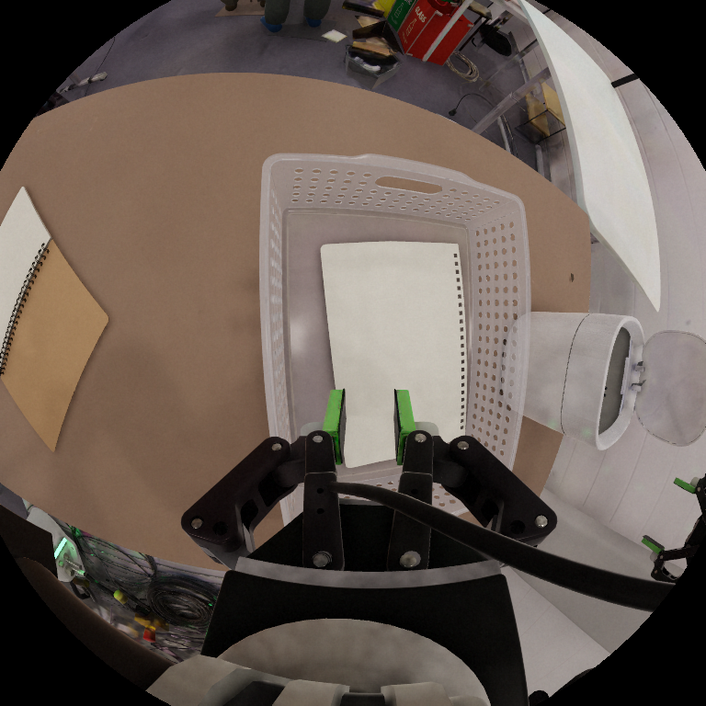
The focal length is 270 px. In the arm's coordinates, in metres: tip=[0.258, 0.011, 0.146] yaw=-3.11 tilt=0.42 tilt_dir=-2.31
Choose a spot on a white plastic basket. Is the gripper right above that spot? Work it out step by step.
White plastic basket: pixel (303, 298)
Spot straight below the gripper: (342, 374)
Gap right in the picture ~ -0.031 m
Gap up in the picture ~ 0.067 m
Picture right, in the arm's axes = (cos(yaw), sin(yaw)) = (cos(-3.11), sin(-3.11)) = (-1.000, -0.032)
Picture up, in the arm's axes = (-sin(yaw), cos(yaw)) = (0.032, -1.000)
Move = gap right * picture right + gap up * picture up = -0.031 * (-1.000, -0.032) + 0.067 * (0.032, -1.000) = (0.033, -0.066) m
Target = tip + move = (0.258, 0.011) + (0.033, -0.066) = (0.291, -0.055) m
Length of the move = sqrt(0.033**2 + (-0.066)**2) = 0.074 m
Lined up (within 0.02 m)? 0.074 >= 0.02, so no
